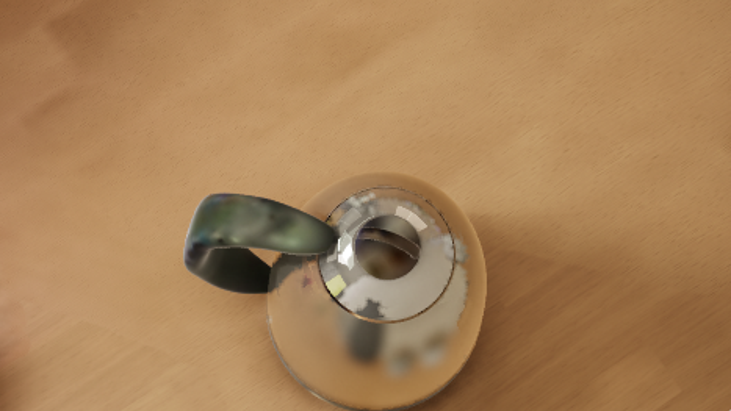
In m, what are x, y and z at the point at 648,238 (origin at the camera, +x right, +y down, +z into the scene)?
(0.206, 0.024, 1.588)

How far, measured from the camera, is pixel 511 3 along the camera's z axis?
1623 millimetres

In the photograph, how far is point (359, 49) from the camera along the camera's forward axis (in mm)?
1611

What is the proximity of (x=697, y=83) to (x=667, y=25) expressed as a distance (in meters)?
0.049

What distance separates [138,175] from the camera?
1584 millimetres

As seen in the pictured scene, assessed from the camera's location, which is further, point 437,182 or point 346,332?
point 437,182

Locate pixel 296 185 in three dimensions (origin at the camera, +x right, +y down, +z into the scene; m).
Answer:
(-0.050, -0.015, 1.587)

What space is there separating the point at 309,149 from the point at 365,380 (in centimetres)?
22.3

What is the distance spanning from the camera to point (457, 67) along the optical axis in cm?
161.1

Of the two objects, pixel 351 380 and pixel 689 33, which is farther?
pixel 689 33

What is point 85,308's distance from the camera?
1561mm

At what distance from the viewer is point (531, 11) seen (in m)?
1.623

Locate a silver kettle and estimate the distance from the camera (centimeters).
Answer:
[327, 349], 141.0 centimeters

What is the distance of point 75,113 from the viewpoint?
5.224ft

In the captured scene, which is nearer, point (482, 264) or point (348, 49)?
point (482, 264)

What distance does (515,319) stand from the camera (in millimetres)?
1571

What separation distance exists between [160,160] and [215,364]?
15.6 centimetres

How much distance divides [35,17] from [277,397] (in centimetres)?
33.4
